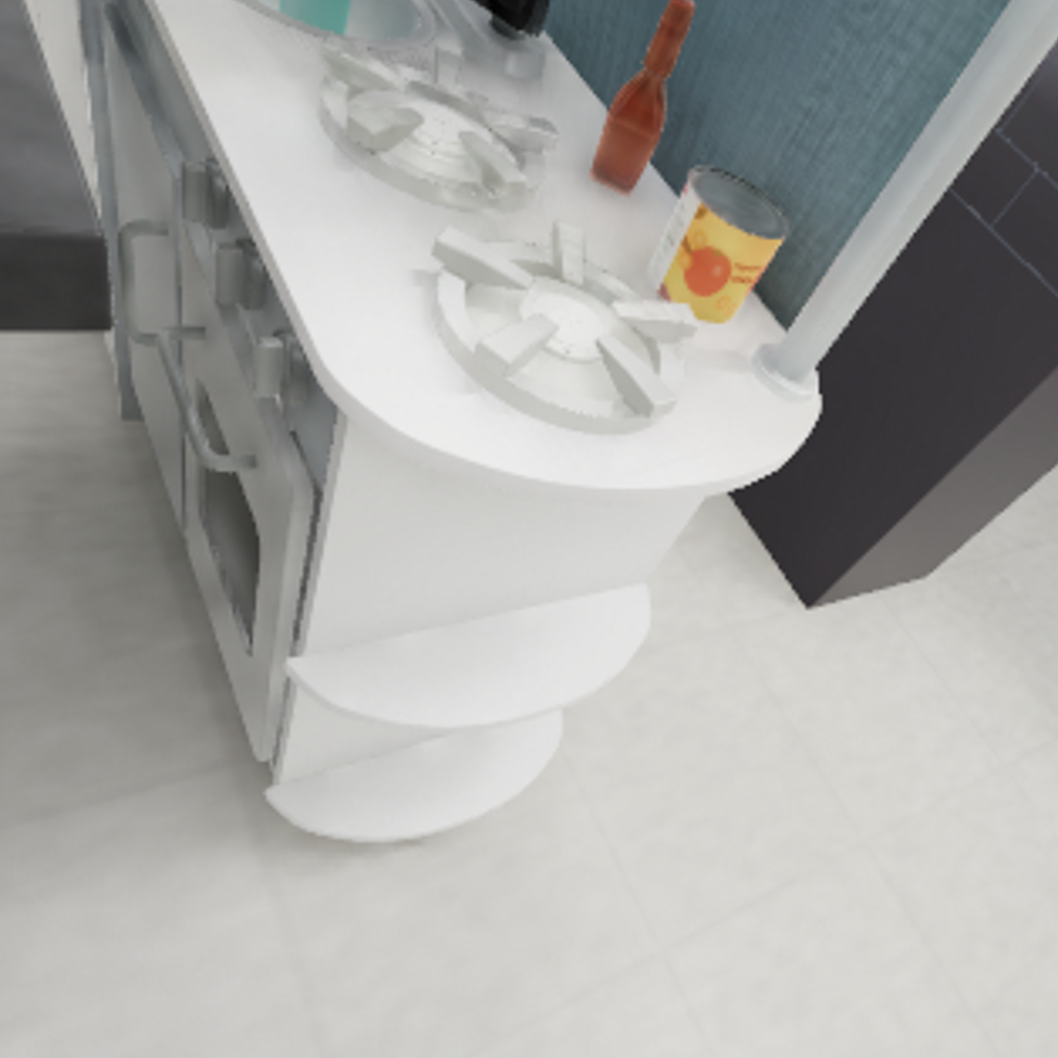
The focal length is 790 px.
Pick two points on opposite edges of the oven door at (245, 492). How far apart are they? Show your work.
Actual span: about 30.7 cm
Edges: (204, 229), (279, 703)
Span in the image = sqrt((279 - 204)^2 + (703 - 229)^2) = 480 px
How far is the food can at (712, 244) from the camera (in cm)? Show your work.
Actual span: about 5.8 cm
Edges: (670, 219), (760, 273)
Span in the image = sqrt((760 - 670)^2 + (273 - 219)^2) = 105 px
Distance from the camera = focal length * actual span / span in the image = 790 * 5.8 / 105 = 43.6 cm
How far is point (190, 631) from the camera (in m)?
0.763
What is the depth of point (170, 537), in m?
0.811
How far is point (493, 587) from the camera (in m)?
0.542
